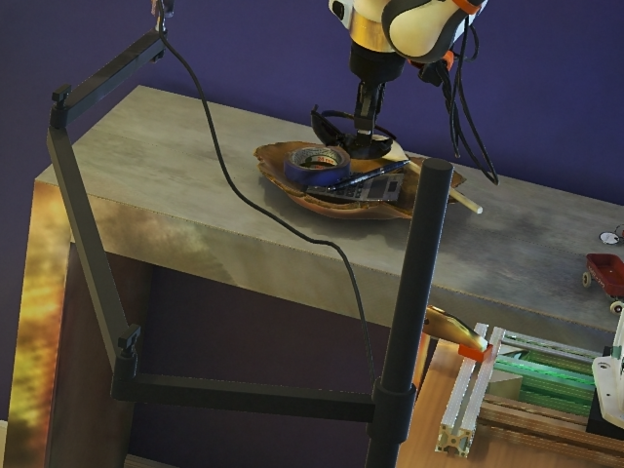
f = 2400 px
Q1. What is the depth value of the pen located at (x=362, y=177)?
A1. Roughly 350 centimetres.

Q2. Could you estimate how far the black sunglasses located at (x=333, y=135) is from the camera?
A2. Approximately 341 centimetres.

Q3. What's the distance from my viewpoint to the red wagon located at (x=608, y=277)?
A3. About 337 centimetres from the camera.

